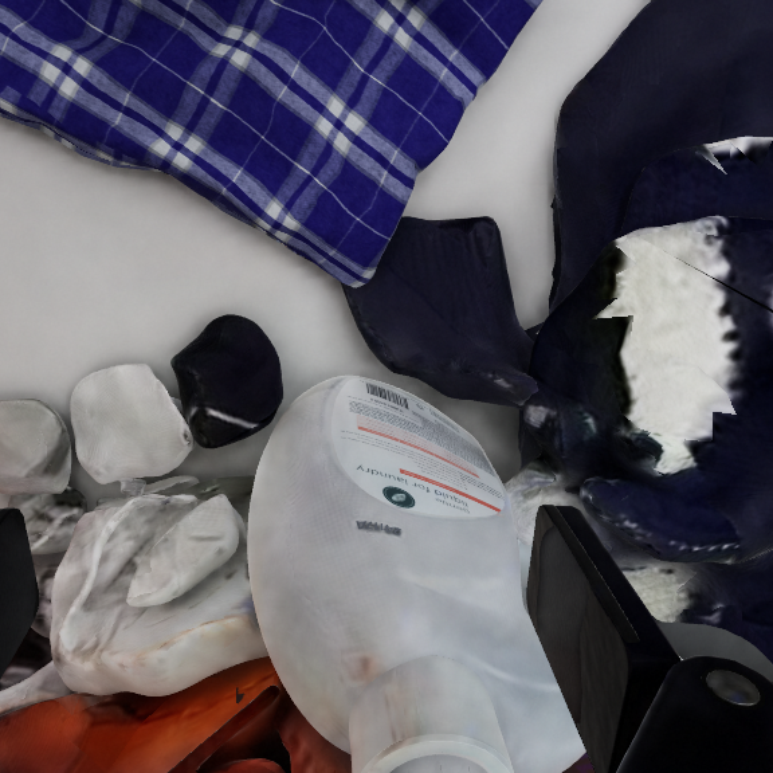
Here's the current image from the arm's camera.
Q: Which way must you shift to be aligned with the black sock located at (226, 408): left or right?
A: Left
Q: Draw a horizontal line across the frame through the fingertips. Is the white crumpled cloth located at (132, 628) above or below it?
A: Below
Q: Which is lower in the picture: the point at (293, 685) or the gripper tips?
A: The point at (293, 685)
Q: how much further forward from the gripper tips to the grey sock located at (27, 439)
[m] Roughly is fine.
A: 0.30 m
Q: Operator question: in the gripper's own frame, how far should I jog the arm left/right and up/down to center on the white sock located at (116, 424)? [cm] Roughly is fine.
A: Left by 13 cm / down by 12 cm
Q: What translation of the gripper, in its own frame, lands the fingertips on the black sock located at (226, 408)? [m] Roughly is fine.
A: Left by 0.05 m / down by 0.10 m / forward by 0.28 m
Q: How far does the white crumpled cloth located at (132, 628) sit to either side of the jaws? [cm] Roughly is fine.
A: Left by 10 cm
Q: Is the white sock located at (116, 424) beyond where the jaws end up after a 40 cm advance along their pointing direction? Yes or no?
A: No
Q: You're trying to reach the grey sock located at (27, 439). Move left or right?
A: Left
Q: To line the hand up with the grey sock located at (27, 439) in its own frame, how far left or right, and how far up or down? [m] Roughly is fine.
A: Left by 0.19 m / down by 0.13 m
